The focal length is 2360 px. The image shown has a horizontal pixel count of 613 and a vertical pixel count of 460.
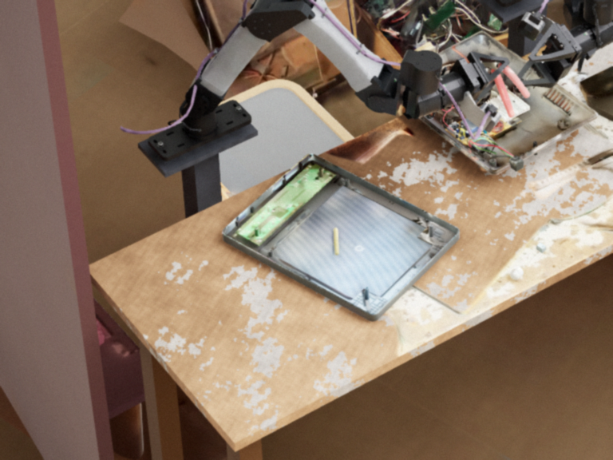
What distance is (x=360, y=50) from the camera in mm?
4253

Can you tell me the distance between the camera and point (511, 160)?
441.9 cm

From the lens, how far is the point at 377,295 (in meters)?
4.266

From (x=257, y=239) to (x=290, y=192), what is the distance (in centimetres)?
13.7

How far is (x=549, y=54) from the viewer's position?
432.6cm

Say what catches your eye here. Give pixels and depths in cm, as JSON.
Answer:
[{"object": "red handled pliers", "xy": [498, 82], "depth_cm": 437.6}, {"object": "dark-framed casing cover", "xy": [390, 263], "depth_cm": 432.1}]

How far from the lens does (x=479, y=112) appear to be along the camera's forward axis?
14.120 ft

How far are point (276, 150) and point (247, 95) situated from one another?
0.601ft

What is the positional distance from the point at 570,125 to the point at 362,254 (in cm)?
51.8

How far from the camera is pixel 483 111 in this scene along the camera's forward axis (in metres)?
4.295

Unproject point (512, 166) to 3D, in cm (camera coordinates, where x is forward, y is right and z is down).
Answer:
(442.4, 38.6, -11.9)

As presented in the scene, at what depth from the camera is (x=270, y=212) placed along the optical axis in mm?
4405

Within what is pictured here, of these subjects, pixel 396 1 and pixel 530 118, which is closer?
pixel 530 118

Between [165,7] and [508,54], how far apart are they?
4.199 feet

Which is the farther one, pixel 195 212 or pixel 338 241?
pixel 195 212

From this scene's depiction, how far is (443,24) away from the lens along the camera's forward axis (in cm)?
583.3

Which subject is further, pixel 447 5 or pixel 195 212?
pixel 447 5

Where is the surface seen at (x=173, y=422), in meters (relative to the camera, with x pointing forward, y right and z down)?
(4.449, -0.251, 0.364)
